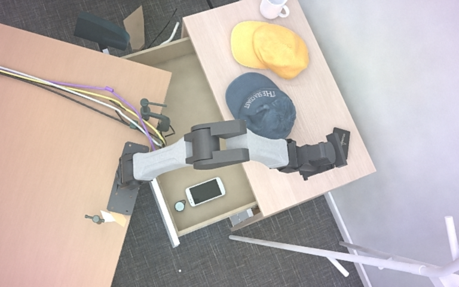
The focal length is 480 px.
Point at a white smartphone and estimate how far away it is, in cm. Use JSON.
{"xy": [203, 191], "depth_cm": 161.9}
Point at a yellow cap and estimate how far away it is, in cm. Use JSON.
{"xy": [254, 37], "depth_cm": 154.4}
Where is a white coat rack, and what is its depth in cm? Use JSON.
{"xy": [400, 263], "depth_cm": 101.6}
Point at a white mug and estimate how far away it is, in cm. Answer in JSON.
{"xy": [273, 5], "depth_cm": 153.1}
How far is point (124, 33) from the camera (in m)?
1.425
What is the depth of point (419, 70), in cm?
129.0
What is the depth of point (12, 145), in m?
1.294
